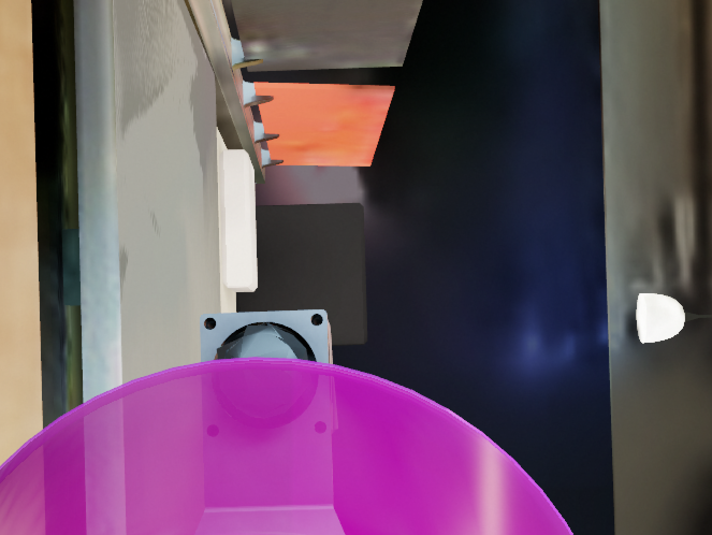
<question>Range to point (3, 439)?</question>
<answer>It's 95 centimetres away.</answer>
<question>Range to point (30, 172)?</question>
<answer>It's 107 centimetres away.</answer>
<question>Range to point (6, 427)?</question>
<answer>It's 96 centimetres away.</answer>
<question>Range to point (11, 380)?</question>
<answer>It's 98 centimetres away.</answer>
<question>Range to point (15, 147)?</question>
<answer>It's 102 centimetres away.</answer>
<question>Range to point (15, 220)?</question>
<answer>It's 101 centimetres away.</answer>
